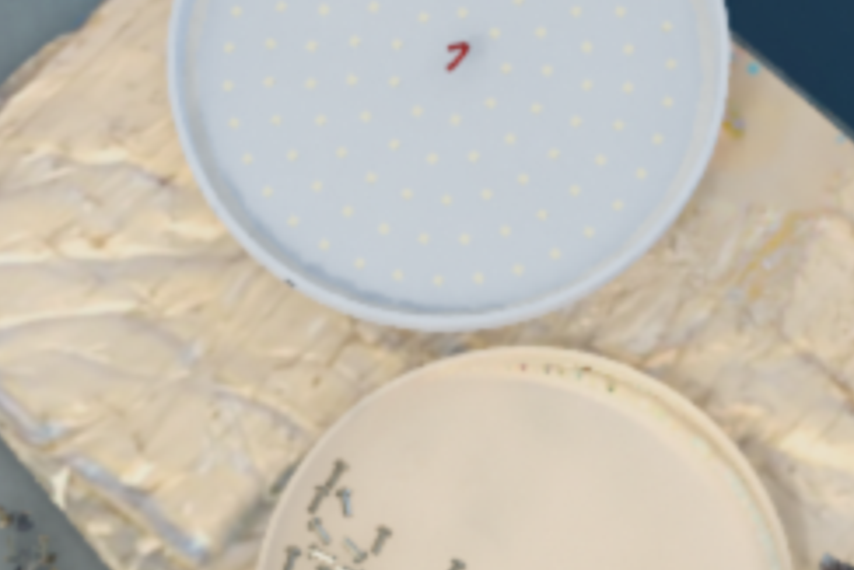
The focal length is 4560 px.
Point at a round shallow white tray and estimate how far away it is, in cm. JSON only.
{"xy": [533, 64], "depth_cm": 143.8}
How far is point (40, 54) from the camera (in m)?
1.460
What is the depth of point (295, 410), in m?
1.413
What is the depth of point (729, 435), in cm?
140.8
